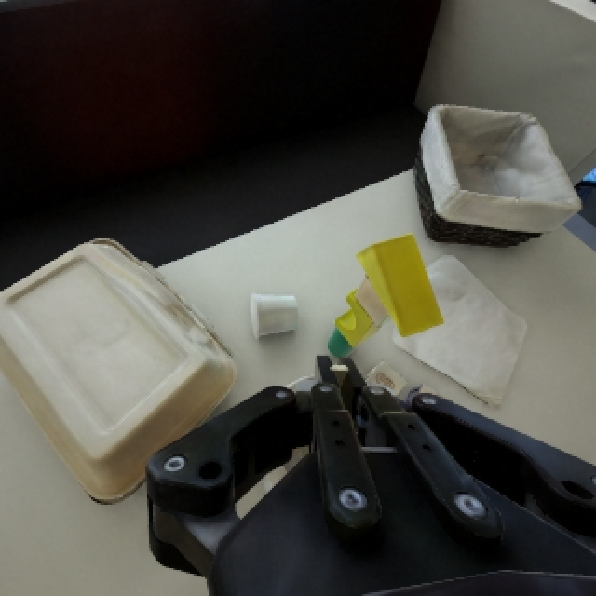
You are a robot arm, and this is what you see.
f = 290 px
Prompt: Determine the physical width of the small white container @ (280, 317). Give it in centimeters. Number only.
Response: 4.8

Prompt: Ignore everything else; how wide is the yellow roof block @ (399, 289), in centimeters? Number only.
Response: 3.2

Prompt: Please tell me whether the white napkin @ (453, 265) or the yellow roof block @ (399, 289) is farther from the camera.
Response: white napkin

